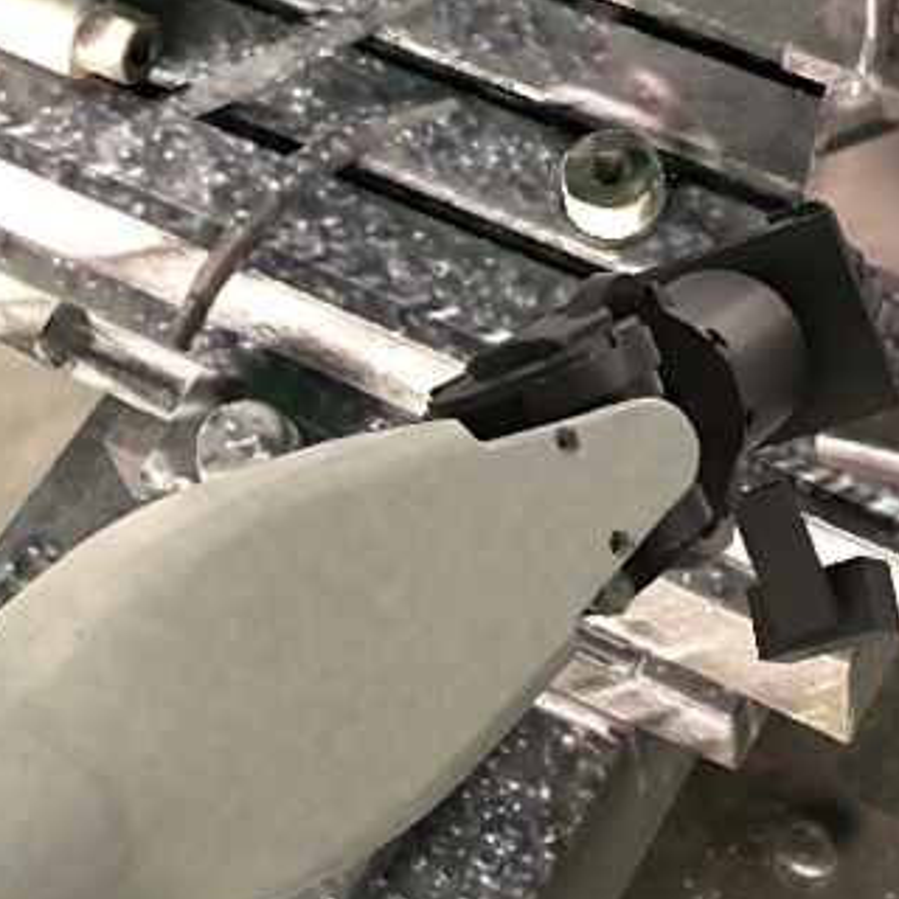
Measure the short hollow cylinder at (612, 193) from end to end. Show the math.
Physical span ≈ 4.4 cm
Endpoints: (612, 129), (612, 235)
Span in the image = 235 - 129 = 106 px
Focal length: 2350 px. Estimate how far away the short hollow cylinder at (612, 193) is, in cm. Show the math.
Depth = focal length × physical span / span in the image = 2350 × 4.4 / 106 = 97.5 cm
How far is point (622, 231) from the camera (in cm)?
94.8
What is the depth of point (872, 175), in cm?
88.6
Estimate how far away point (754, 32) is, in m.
1.012
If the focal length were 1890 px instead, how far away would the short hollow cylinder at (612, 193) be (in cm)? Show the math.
Depth = focal length × physical span / span in the image = 1890 × 4.4 / 106 = 78.5 cm
